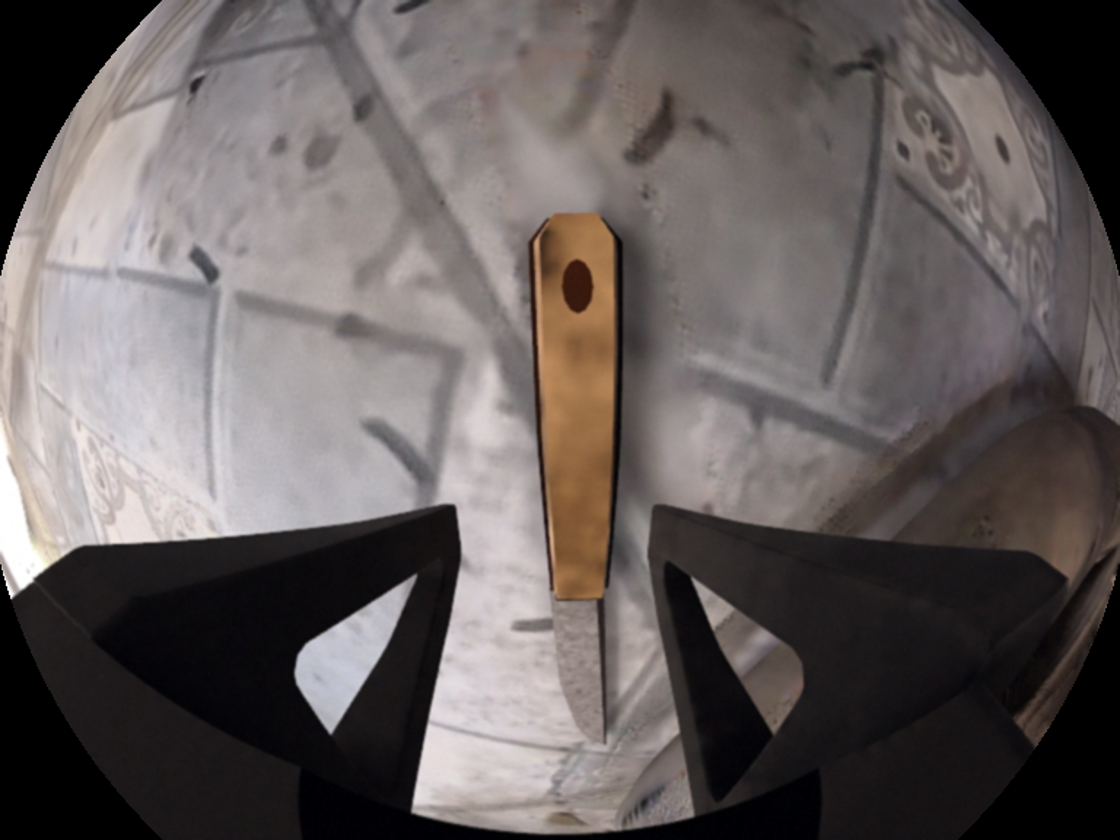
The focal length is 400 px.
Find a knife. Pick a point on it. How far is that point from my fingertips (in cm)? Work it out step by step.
Where the fingertips would meet: pixel (554, 531), depth ≈ 8.9 cm
Knife: pixel (582, 299), depth ≈ 8.3 cm
Ahead = object depth − fingertip depth = 8.3 − 8.9 = -0.6 cm
Right of the fingertips ≈ 0.6 cm
Down from the fingertips ≈ -5.2 cm
Straight-line distance = √(ahead² + right² + down²) = √((-0.6)² + 0.6² + (-5.2)²) = 5.3 cm
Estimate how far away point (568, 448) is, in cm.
9.2
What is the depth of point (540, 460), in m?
0.099
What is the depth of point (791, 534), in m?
0.043
